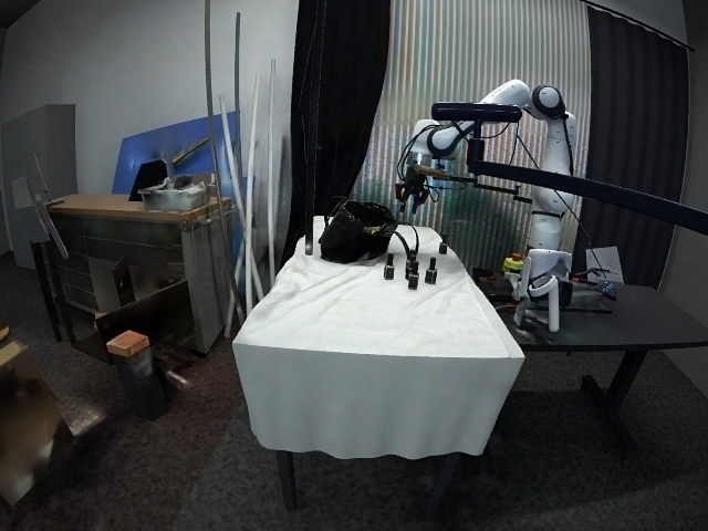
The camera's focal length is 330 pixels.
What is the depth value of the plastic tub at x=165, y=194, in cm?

142 centimetres

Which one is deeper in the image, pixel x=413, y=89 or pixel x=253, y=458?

pixel x=413, y=89

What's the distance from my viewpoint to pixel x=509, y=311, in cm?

101 centimetres

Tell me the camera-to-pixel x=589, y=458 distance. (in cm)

111 centimetres

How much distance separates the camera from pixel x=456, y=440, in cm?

70 centimetres

